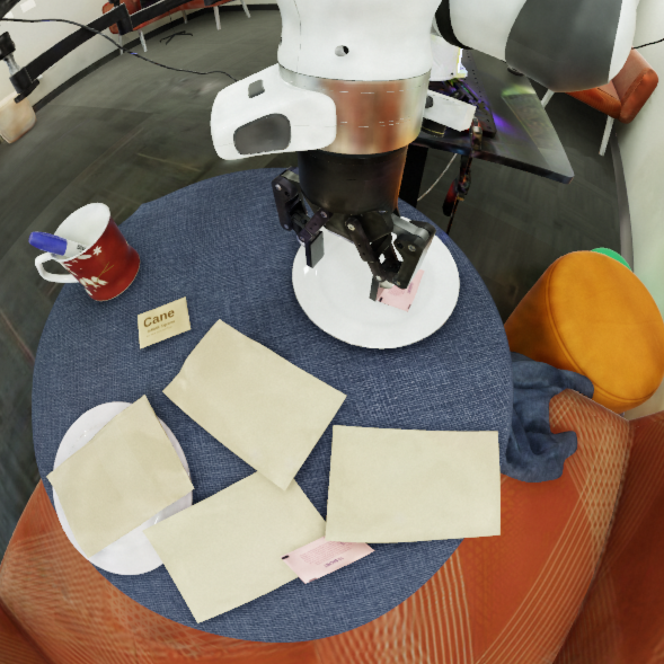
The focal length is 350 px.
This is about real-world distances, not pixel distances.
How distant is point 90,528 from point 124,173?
1976 mm

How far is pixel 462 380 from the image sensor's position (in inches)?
13.59

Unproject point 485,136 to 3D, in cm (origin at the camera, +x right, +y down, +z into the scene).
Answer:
(25.6, -32.5, 48.5)

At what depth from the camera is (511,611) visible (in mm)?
423

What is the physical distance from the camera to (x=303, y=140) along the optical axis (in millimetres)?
169

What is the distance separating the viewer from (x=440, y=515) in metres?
0.285

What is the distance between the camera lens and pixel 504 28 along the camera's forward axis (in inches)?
4.70

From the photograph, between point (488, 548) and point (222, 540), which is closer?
point (222, 540)

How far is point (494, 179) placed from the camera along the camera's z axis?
150.5 centimetres

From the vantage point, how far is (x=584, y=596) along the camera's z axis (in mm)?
420

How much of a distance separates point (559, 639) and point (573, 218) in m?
1.732

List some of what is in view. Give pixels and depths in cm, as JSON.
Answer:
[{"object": "beige paper", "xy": [115, 469], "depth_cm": 28.5}, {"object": "sugar packet", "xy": [174, 321], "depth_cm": 37.6}]

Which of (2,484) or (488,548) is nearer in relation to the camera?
(488,548)

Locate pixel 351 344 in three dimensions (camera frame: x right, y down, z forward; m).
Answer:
(0.020, 0.013, 0.366)

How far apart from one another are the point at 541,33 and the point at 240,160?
1731mm

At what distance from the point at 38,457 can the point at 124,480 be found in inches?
6.15

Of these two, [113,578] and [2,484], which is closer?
[113,578]

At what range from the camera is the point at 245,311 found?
1.263 feet
